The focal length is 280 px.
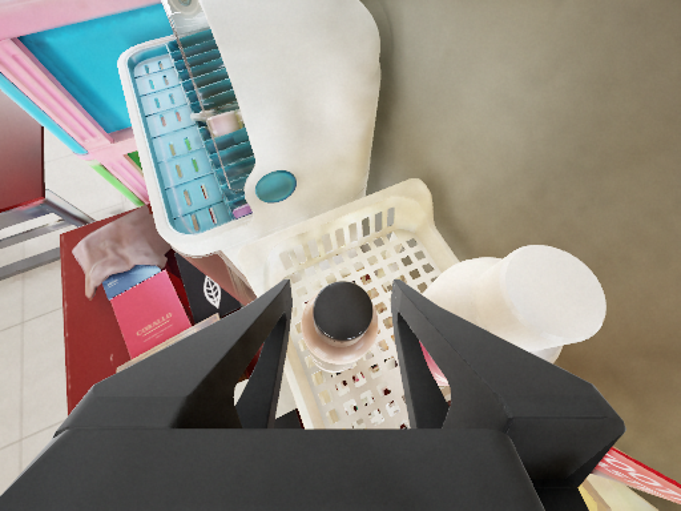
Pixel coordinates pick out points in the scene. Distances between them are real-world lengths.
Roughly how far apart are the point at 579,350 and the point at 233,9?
298 millimetres

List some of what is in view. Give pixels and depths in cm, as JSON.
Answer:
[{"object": "pinkish red box", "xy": [146, 324], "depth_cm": 49.4}, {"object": "blue box", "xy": [120, 280], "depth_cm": 52.9}, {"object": "mauve cloth", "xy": [140, 233], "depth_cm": 56.6}]

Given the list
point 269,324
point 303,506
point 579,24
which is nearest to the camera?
point 303,506

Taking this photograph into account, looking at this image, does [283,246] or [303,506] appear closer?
[303,506]

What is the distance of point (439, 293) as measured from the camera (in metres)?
0.124

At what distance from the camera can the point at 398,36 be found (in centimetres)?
22.1

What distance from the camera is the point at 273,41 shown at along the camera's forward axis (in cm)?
17.1

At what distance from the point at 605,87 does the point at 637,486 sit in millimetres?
154

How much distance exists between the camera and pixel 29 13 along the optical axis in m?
0.365

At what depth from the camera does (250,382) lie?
0.315 feet

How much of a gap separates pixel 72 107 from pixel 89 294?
0.332 meters

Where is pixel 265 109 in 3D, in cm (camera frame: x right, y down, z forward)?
(-5.2, -10.1, 19.2)

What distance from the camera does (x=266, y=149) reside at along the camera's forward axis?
8.70 inches

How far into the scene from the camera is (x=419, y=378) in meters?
0.097

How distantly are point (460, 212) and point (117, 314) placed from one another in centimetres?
58.9

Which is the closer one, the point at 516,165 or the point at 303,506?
the point at 303,506

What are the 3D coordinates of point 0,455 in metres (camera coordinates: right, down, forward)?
(-1.312, 0.773, 1.071)

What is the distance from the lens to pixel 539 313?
8.6cm
